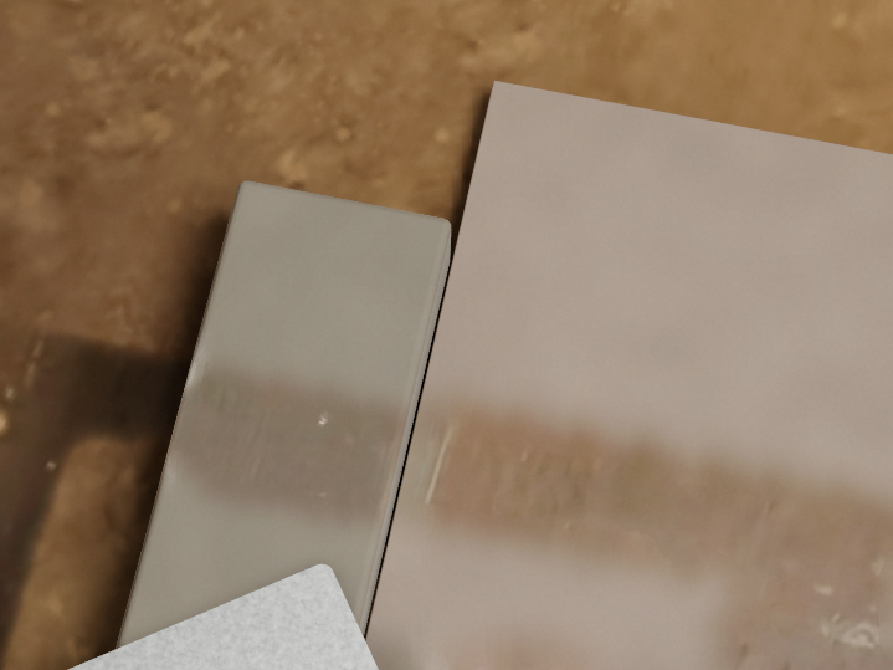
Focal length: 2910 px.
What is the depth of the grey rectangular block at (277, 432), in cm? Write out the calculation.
Actual span: about 11.8 cm
Endpoints: (179, 410), (403, 461)
Span in the image = sqrt((403 - 179)^2 + (461 - 410)^2) = 230 px
Depth = focal length * actual span / span in the image = 2910 * 11.8 / 230 = 149.3 cm
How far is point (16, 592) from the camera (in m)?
1.509
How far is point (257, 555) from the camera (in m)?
1.459
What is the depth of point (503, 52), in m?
1.627
